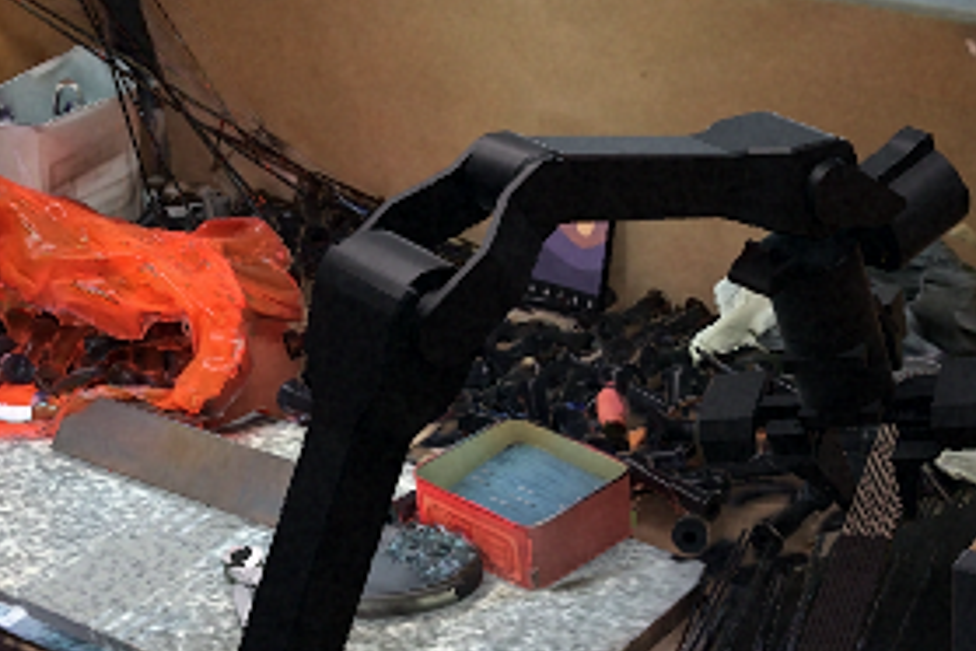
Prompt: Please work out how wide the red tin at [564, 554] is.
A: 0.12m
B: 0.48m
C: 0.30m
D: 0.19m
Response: A

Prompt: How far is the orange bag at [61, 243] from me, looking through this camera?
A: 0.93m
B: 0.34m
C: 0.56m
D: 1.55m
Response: D

